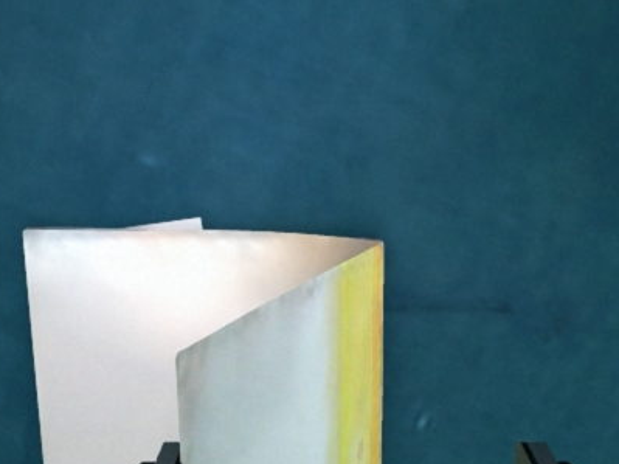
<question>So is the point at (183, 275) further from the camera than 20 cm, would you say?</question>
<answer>Yes.</answer>
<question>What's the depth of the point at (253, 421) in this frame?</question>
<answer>The camera is 21.3 cm from the point at (253, 421).</answer>
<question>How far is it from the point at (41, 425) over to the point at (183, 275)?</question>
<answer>Roughly 9.1 cm in a straight line.</answer>
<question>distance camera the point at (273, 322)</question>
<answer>Its depth is about 21.9 cm.</answer>
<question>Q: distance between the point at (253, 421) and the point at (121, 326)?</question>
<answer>I'd say 11.5 cm.</answer>
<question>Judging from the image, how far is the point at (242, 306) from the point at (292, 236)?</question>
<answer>About 3.7 cm apart.</answer>
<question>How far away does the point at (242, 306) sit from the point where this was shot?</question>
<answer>The depth is 31.0 cm.</answer>
